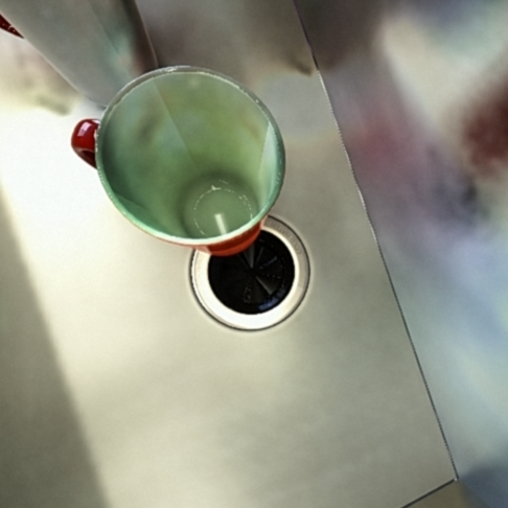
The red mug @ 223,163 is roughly 9.1 cm across.
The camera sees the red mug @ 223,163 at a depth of 18.3 cm.
